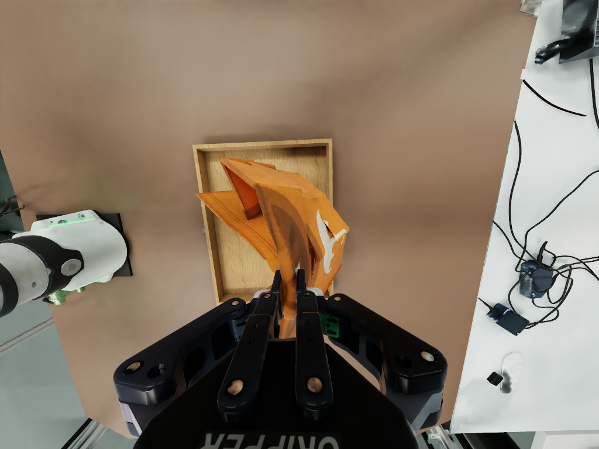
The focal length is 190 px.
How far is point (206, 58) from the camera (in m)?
0.402
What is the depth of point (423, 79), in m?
0.412
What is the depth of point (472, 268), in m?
0.504
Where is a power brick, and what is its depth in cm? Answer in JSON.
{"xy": [526, 284], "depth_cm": 49.5}
